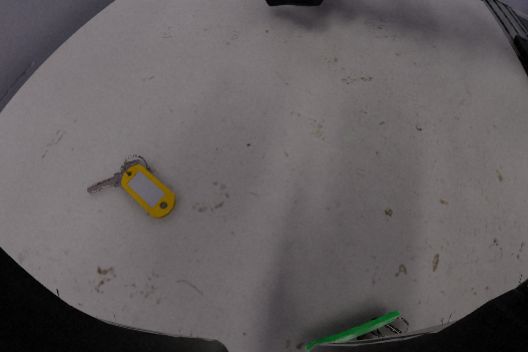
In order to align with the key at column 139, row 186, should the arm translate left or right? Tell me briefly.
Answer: That's left.
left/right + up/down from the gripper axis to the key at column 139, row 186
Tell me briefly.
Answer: Move the gripper 8.9cm to the left and 2.7cm up.
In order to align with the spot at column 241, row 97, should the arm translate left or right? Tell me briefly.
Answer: That's left.
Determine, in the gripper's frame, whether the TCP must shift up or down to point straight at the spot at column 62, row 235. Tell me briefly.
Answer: You'd move down.
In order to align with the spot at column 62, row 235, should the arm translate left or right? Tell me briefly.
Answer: That's left.
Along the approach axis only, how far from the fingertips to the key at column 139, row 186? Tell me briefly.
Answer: About 10.7cm.
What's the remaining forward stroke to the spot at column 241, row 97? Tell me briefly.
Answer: About 15.4cm.
